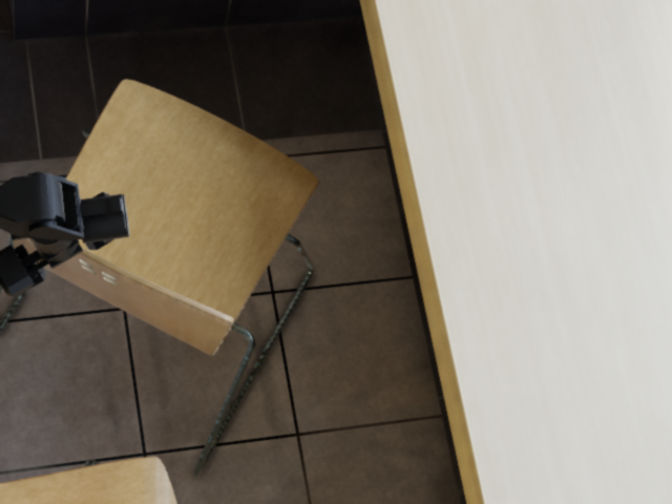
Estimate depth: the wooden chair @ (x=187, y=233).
284 cm
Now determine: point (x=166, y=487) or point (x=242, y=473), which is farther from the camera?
point (x=242, y=473)
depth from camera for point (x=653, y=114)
274 cm
